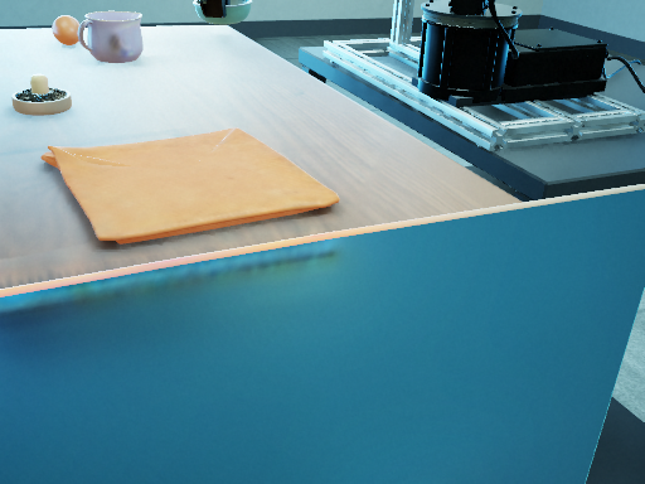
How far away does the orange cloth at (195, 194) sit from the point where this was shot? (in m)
The camera is 0.428 m from the orange cloth at (195, 194).
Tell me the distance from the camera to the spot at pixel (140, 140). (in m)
That's 0.532 m.
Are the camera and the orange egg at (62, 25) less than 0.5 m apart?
no
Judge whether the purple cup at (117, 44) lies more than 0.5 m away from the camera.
yes
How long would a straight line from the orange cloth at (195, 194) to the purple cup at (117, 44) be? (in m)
approx 0.365 m
